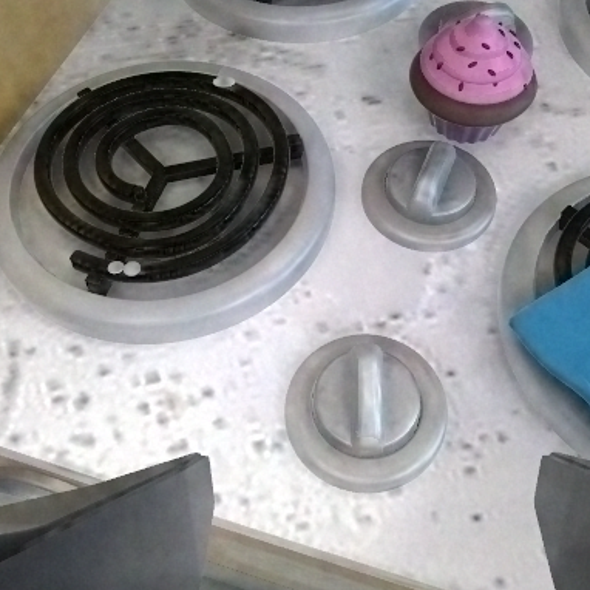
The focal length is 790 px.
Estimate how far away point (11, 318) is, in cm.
28.4
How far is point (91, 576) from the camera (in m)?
0.07
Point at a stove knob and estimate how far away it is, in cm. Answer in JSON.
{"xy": [385, 402], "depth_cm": 25.6}
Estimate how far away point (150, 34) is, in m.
0.38
